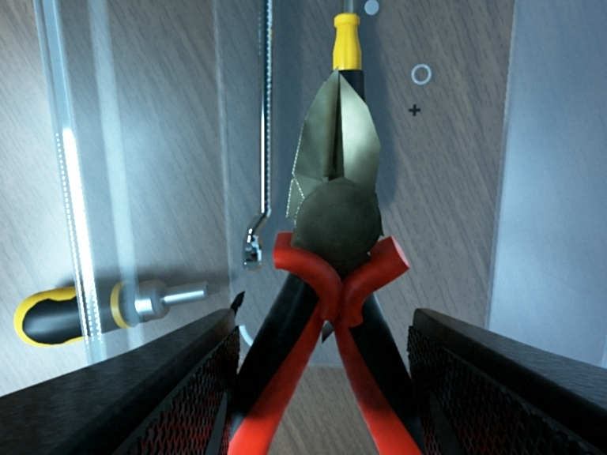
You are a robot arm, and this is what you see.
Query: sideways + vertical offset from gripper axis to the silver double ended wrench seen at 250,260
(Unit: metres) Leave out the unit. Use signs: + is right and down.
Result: [-0.032, 0.040]
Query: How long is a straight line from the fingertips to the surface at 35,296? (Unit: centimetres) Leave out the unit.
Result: 21.8
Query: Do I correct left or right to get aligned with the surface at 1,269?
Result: left
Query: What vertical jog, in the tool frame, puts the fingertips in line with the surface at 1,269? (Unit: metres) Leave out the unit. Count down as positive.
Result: 0.063
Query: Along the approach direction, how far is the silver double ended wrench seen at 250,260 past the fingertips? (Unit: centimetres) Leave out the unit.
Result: 12.6
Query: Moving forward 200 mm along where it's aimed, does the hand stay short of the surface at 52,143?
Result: Nope.
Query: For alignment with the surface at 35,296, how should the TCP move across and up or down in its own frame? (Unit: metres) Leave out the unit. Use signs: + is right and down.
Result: [-0.155, 0.068]
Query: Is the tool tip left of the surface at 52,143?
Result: Nope.
